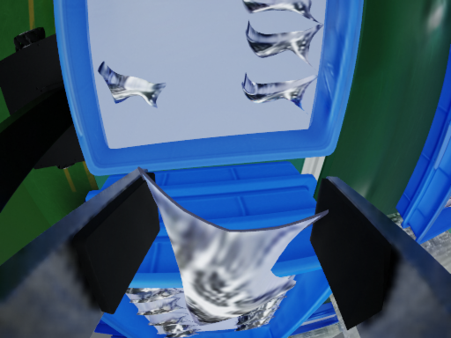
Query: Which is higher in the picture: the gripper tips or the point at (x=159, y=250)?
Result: In the picture, the gripper tips appear higher than the point at (x=159, y=250).
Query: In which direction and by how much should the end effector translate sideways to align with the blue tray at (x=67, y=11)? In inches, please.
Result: Seen from the wrist camera, the blue tray at (x=67, y=11) is offset from the fingertips by 7.9 in to the left.
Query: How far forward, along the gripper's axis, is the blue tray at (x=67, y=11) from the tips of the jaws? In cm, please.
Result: Measured along the approach axis, the fingertips are short of the blue tray at (x=67, y=11) by 14.7 cm.
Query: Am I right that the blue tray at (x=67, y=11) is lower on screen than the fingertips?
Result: No.
